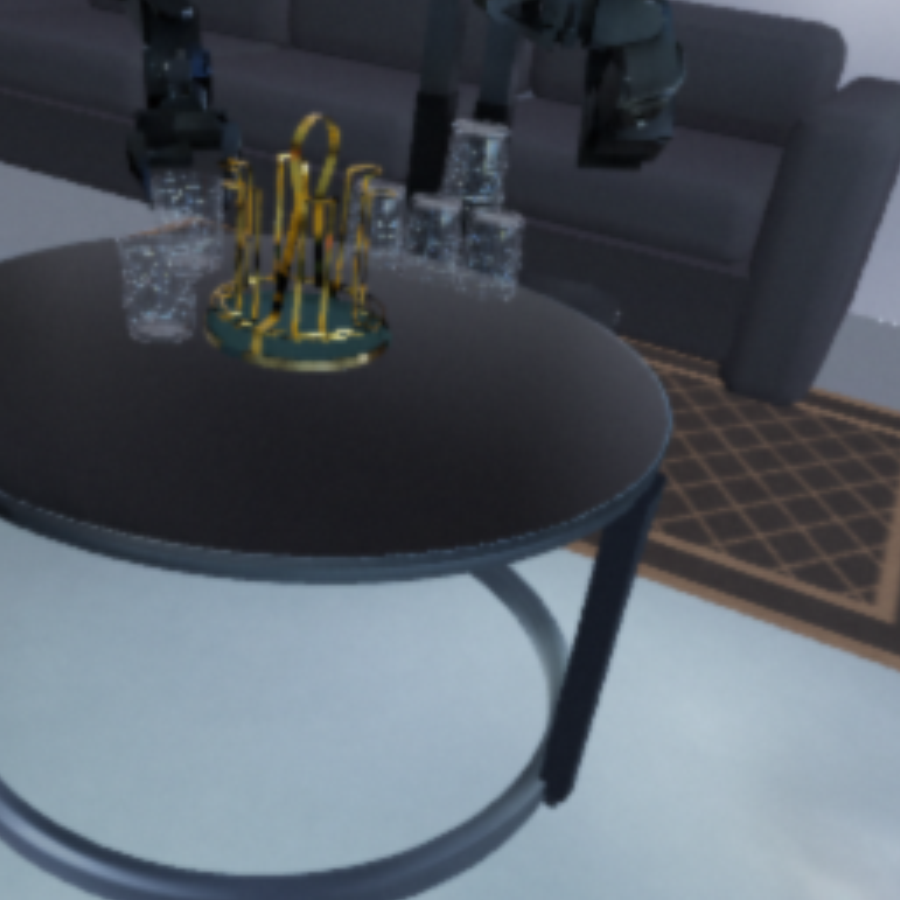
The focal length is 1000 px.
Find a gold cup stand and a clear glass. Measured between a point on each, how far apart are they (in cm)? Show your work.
Gold cup stand: pixel (257, 341), depth ≈ 99.4 cm
Clear glass: pixel (478, 166), depth ≈ 116.9 cm
Gap across the image ≈ 33.2 cm
Depth gap = 116.9 − 99.4 = 17.5 cm
Distance = √(gap across the image² + depth gap²) = √(33.2² + 17.5²) = 37.5 cm
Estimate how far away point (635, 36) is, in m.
1.101
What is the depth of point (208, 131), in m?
1.106
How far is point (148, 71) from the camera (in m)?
1.116
